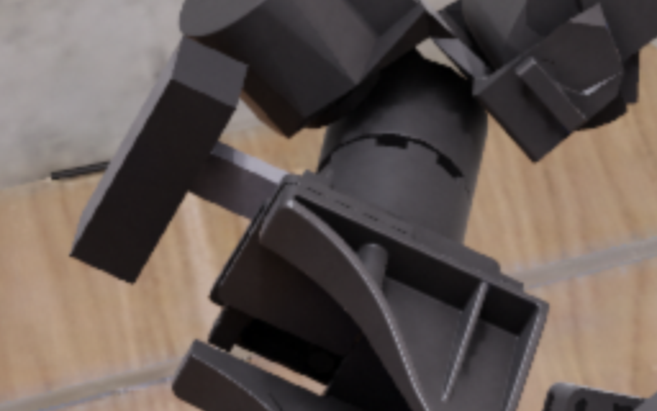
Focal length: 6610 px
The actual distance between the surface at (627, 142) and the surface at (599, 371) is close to 21 centimeters.
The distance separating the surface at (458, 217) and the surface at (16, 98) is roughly 63 centimeters.
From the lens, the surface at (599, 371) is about 264 centimeters away.
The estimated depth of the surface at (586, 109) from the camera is 233 centimeters.
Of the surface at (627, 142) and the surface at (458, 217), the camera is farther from the surface at (627, 142).
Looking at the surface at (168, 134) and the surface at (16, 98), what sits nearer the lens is the surface at (168, 134).
